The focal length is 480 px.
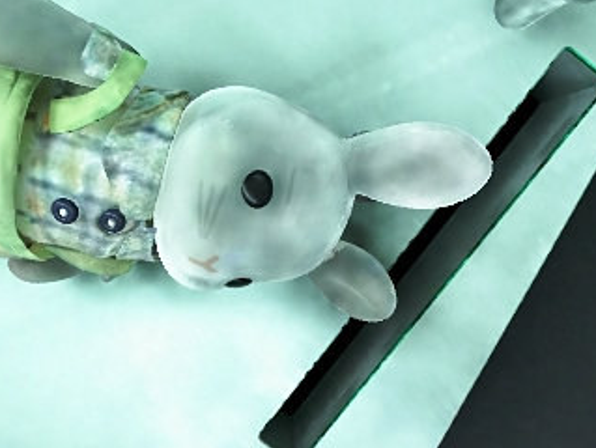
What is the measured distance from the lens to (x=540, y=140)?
10.5 cm

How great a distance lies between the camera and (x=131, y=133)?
6.3cm

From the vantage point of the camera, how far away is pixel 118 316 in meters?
0.091

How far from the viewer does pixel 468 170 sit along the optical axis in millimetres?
68

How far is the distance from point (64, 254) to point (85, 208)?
0.052ft

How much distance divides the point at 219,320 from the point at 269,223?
0.124ft

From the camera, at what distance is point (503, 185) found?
0.105 m

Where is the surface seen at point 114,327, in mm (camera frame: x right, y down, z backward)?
(-37, 21, -92)

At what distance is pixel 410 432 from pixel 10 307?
0.086m

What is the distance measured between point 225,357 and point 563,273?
8.9 centimetres

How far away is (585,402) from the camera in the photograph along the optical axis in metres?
0.132

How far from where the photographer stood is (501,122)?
96 millimetres

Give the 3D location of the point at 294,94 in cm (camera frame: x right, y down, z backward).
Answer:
(-0.2, -2.3, -9.2)

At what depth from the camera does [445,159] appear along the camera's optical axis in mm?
69

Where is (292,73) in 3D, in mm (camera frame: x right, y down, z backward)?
(-2, -27, -92)

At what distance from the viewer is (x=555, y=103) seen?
111mm
